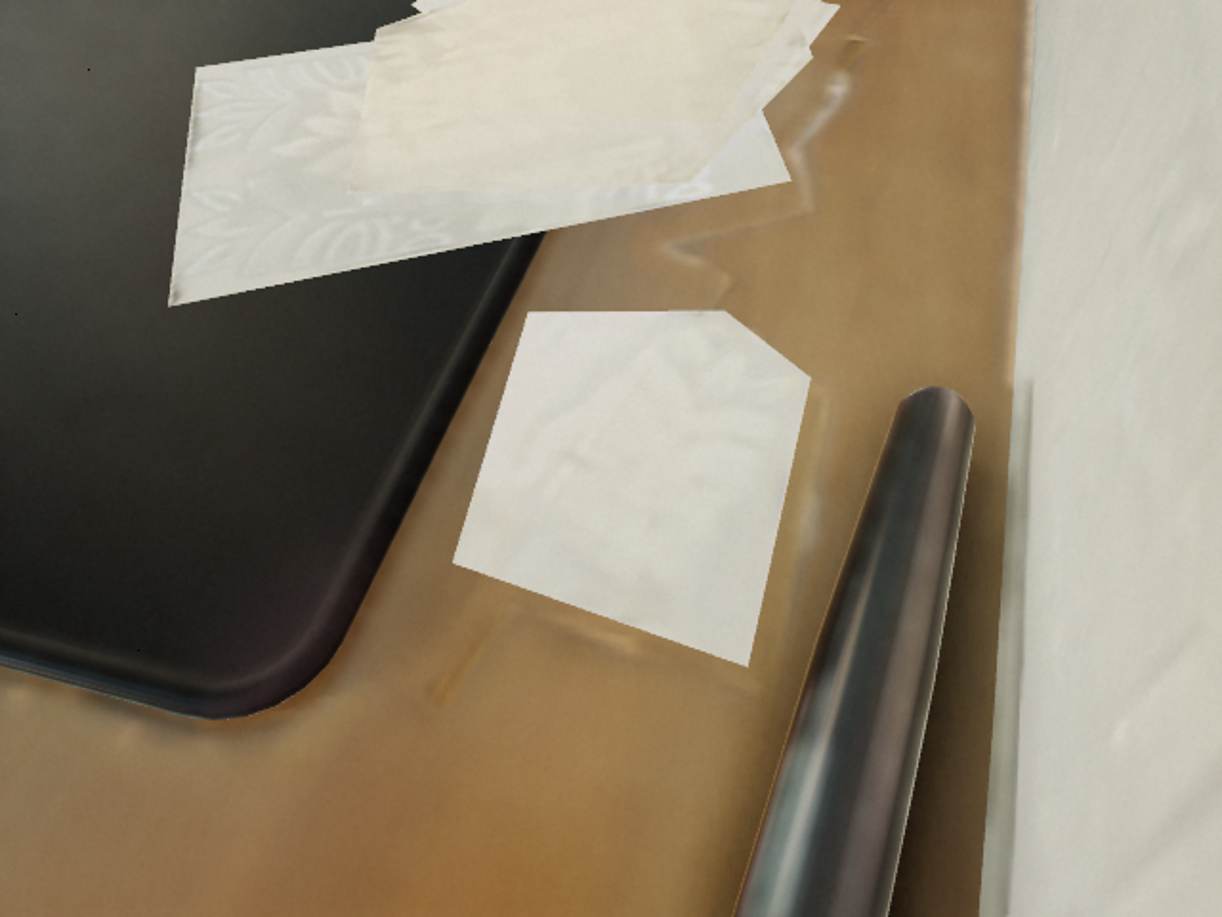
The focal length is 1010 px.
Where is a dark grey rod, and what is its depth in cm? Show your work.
Location: (879, 684)
Edge pixels: (813, 644), (935, 681)
Size in the image = √((935 − 813)² + (681 − 644)²) = 127 px
Physical size ≈ 1.4 cm
Distance = focal length × physical size ÷ size in the image = 1010 × 1.4 ÷ 127 = 11.1 cm
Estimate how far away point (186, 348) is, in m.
0.16
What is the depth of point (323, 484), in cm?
14.5
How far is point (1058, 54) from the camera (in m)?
0.17
